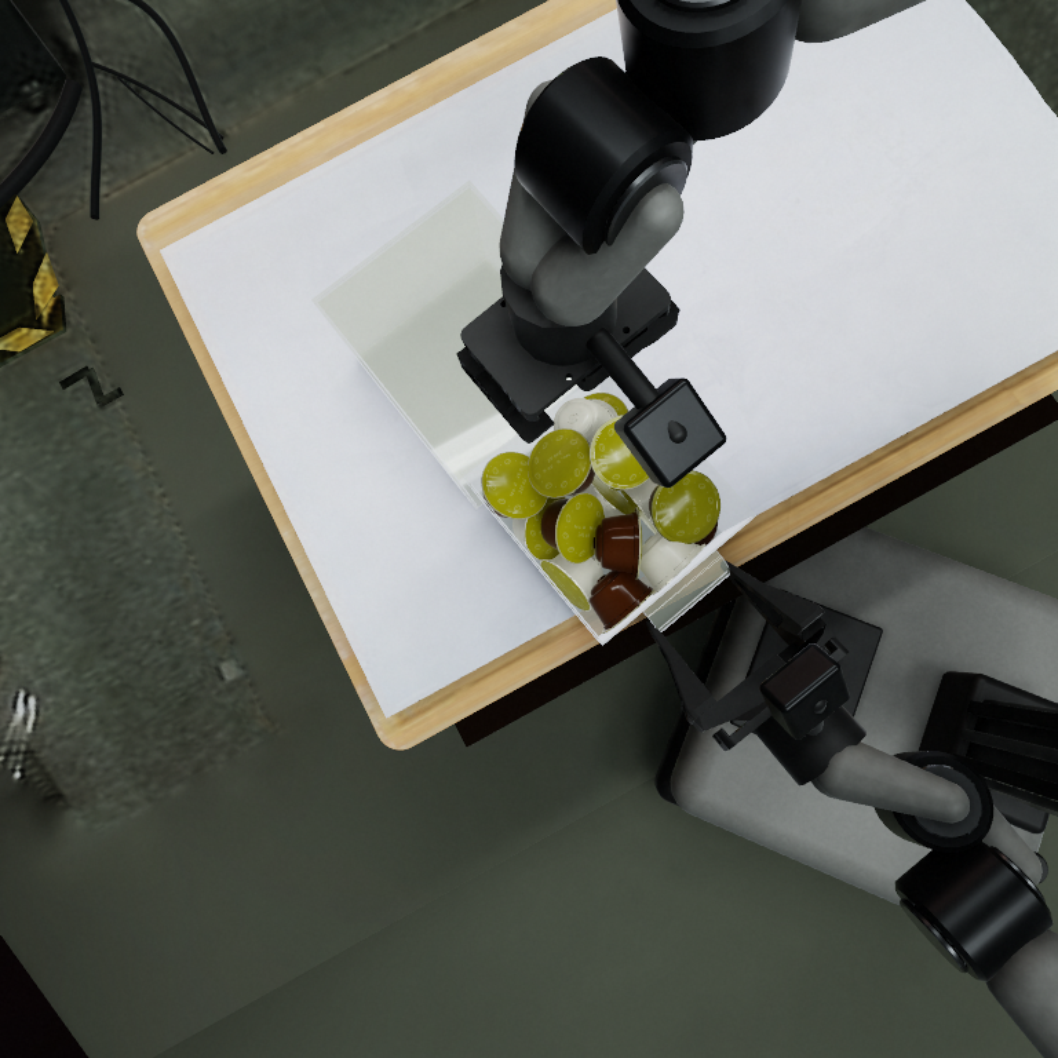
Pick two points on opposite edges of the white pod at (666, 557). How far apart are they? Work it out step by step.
Actual size ≈ 3.6 cm
Edges: (647, 538), (680, 571)
Size in pixels = √((680 - 647)² + (571 - 538)²) = 47 px
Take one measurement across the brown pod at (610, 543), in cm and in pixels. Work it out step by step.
Actual size ≈ 3.9 cm
Edges: (592, 543), (641, 543)
Size in pixels = 641 - 592 = 49 px
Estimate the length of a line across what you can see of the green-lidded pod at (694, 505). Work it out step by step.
Actual size ≈ 5.5 cm
Edges: (654, 523), (718, 495)
Size in pixels = √((718 - 654)² + (523 - 495)²) = 70 px
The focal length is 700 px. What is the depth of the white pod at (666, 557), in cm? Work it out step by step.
Depth = focal length · actual size / size in pixels = 700 · 3.6 / 47 = 53.6 cm
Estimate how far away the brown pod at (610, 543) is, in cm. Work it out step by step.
Depth = focal length · actual size / size in pixels = 700 · 3.9 / 49 = 55.7 cm
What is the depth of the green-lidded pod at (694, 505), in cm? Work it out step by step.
Depth = focal length · actual size / size in pixels = 700 · 5.5 / 70 = 55.0 cm
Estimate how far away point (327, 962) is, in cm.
113.0
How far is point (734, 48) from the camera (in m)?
0.23
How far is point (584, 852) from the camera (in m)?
1.13
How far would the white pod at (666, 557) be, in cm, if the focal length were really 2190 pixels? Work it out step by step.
Depth = focal length · actual size / size in pixels = 2190 · 3.6 / 47 = 167.7 cm
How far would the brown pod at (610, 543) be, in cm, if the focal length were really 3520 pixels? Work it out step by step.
Depth = focal length · actual size / size in pixels = 3520 · 3.9 / 49 = 280.2 cm
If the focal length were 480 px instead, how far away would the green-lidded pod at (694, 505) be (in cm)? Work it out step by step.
Depth = focal length · actual size / size in pixels = 480 · 5.5 / 70 = 37.7 cm
